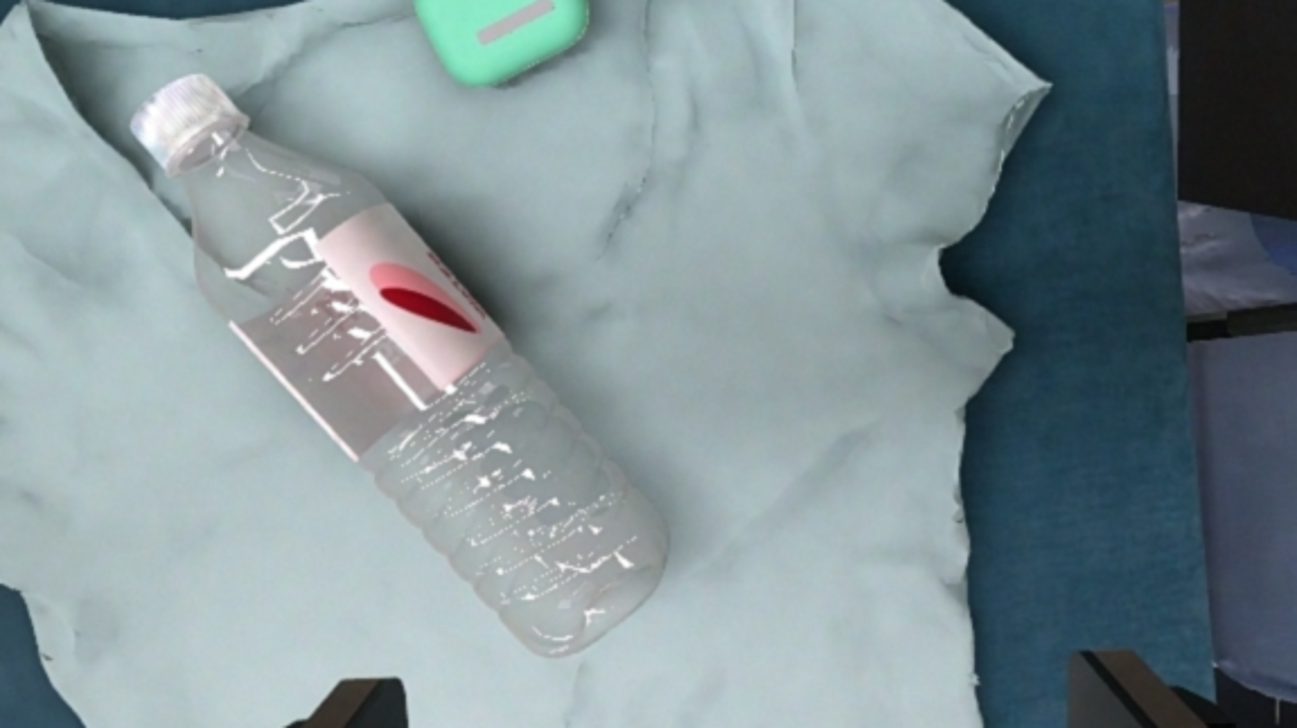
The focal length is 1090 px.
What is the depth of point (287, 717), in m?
0.44
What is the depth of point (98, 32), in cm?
38.0
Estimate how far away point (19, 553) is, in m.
0.42
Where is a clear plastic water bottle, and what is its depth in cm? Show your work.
Location: (357, 336)
Edge pixels: (192, 137), (631, 612)
Span in the image = sqrt((631 - 192)**2 + (612 - 137)**2) = 647 px
Actual span ~ 21.0 cm
Depth = focal length * actual span / span in the image = 1090 * 21.0 / 647 = 35.4 cm
